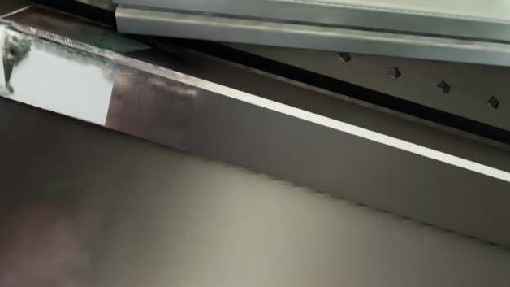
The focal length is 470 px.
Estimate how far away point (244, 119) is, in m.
0.202
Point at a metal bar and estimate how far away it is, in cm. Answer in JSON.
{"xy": [114, 61], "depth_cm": 19.6}
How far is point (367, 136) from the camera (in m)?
0.201
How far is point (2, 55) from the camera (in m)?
0.199
